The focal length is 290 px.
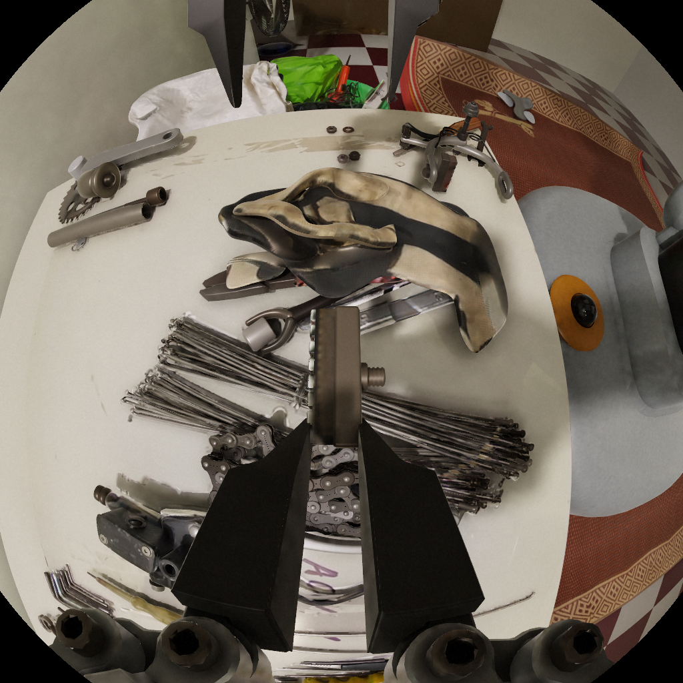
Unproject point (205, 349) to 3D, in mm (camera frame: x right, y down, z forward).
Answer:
(-94, 6, 187)

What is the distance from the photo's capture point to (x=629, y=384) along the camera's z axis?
230 mm

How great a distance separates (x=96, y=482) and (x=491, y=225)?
442mm

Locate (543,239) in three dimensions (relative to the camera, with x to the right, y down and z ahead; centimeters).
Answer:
(26.0, -13.1, 29.6)

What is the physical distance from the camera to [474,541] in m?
0.169

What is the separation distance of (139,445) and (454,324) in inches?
10.68

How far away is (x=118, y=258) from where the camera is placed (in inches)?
9.20

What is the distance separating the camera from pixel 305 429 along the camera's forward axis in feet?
0.227

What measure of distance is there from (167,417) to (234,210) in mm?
160

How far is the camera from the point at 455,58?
713mm

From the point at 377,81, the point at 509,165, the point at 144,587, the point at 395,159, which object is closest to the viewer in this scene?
the point at 144,587

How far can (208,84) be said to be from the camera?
36.4 cm

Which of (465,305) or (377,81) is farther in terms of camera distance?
(377,81)

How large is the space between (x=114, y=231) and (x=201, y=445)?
0.259 metres

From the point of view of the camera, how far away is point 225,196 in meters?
0.248

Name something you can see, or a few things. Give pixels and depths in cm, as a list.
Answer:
- wrench [261, 335]: 19.3 cm

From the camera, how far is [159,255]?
0.762 ft

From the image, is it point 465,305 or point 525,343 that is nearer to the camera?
point 465,305
